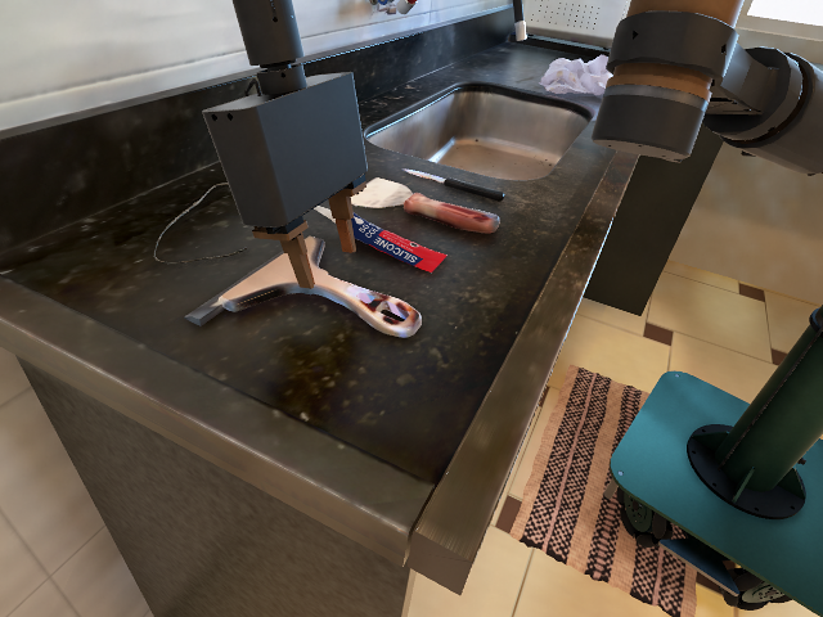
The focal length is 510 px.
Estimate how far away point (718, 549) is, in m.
1.023
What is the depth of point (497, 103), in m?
1.277
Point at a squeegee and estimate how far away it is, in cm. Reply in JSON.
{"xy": [251, 287], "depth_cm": 48.4}
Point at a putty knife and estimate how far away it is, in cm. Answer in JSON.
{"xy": [450, 216], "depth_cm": 63.5}
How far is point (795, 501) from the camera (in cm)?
111.4
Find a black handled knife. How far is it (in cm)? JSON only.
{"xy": [458, 184], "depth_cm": 73.0}
